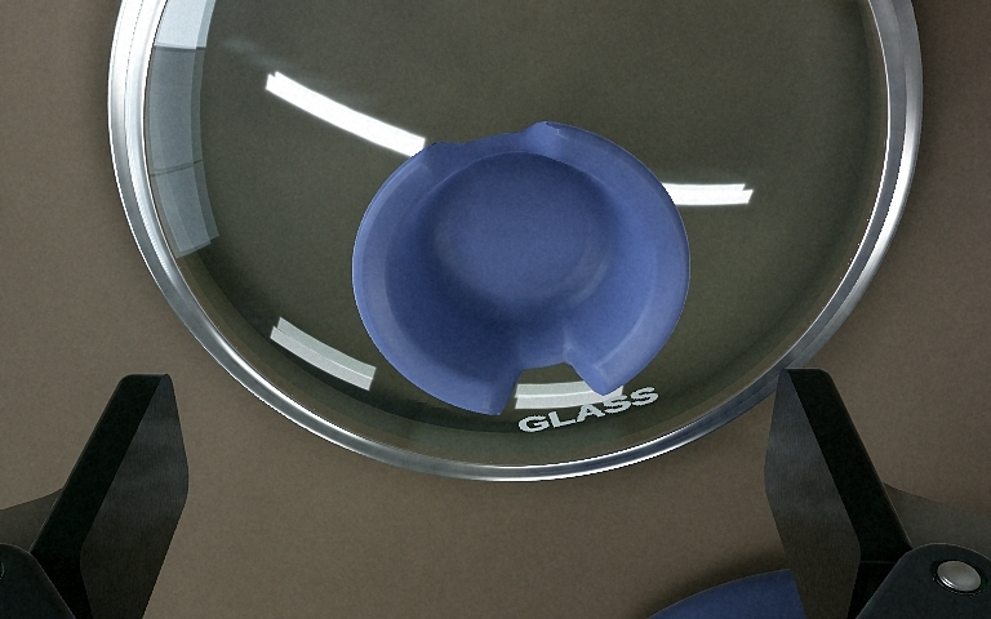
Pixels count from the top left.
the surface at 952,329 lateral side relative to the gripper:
right
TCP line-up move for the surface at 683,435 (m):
right: 0.050; down: 0.072
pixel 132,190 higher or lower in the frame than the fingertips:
higher
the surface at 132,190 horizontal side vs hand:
left
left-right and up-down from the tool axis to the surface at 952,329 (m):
right: 0.117; down: 0.050
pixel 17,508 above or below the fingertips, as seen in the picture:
below
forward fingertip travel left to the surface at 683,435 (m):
0.079
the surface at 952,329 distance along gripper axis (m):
0.093
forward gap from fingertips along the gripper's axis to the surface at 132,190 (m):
0.079
